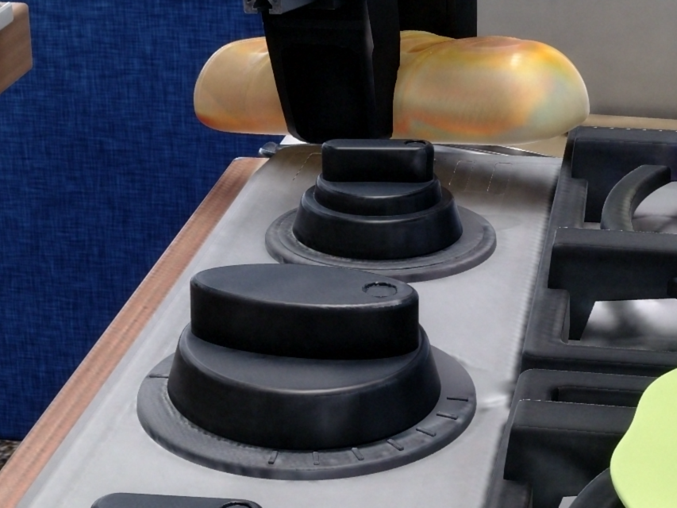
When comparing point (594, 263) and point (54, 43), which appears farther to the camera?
point (54, 43)

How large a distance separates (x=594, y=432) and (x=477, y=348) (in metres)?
0.075

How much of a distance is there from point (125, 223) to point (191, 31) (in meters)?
0.158

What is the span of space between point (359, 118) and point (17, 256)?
97.0cm

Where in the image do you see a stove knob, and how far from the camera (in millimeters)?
(376, 194), 371 millimeters

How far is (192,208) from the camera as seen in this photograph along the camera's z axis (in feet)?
4.296

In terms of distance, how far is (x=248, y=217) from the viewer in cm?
40.1

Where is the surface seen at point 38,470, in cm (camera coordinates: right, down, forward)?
(-5.3, 3.8, 31.6)

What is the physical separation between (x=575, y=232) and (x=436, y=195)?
0.157ft

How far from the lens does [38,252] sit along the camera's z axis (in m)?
1.346

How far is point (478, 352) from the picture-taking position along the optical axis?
333 mm

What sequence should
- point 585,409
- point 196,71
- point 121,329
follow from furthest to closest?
point 196,71, point 121,329, point 585,409

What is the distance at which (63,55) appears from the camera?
4.214 feet

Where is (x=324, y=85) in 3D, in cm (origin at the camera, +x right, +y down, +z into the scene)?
(-0.3, -3.9, 41.5)

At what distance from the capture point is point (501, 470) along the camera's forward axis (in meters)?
0.269

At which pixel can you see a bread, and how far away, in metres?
(507, 98), 0.396 metres

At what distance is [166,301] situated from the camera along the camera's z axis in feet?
1.204

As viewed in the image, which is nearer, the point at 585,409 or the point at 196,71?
the point at 585,409

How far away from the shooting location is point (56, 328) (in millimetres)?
1367
